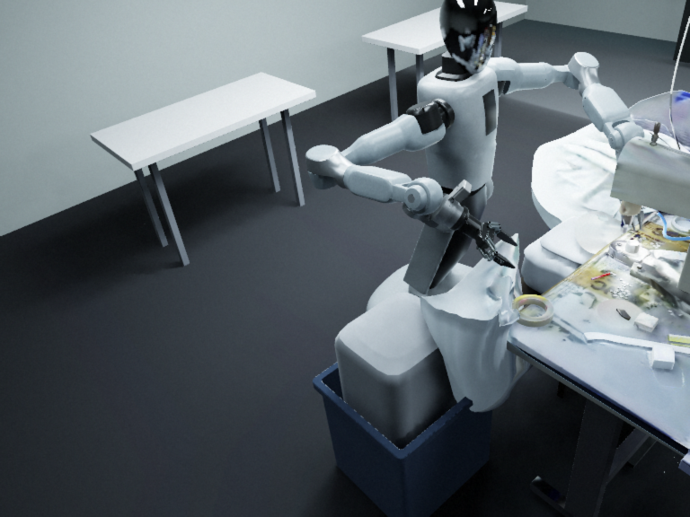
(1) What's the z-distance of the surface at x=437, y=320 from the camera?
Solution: Approx. 1.64 m
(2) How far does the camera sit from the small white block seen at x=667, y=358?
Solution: Approx. 1.43 m
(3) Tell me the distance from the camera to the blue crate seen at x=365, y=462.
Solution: Approx. 1.92 m
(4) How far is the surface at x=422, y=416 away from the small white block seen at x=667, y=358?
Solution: Approx. 0.70 m
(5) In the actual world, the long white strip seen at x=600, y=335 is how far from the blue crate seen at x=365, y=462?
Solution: Approx. 0.85 m
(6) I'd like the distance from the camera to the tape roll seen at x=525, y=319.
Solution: Approx. 1.61 m
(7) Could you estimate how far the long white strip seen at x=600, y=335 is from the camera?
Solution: Approx. 1.55 m
